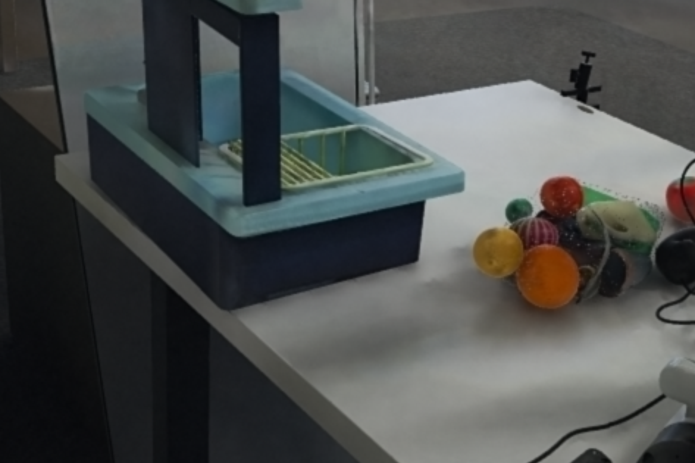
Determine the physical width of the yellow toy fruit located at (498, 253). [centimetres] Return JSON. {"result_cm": 4.8}
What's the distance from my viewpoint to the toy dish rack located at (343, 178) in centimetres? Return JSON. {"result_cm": 112.5}
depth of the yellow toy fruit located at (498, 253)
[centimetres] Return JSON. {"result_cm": 113.2}
